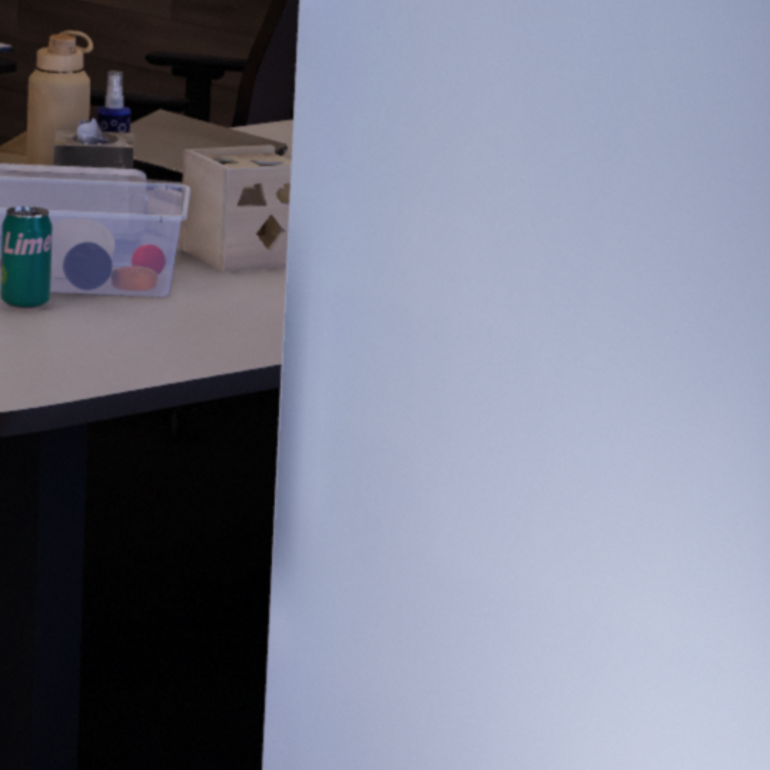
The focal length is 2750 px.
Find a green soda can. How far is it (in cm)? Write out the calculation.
Position in the image: (17, 279)
Opposite edges: (24, 309), (27, 206)
Span in pixels = √((27 − 24)² + (309 − 206)²) = 103 px
Actual span ≈ 13.3 cm
Distance = focal length × actual span ÷ span in pixels = 2750 × 13.3 ÷ 103 = 355.1 cm
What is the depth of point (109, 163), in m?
3.844
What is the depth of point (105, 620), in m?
4.483
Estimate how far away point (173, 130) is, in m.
4.409
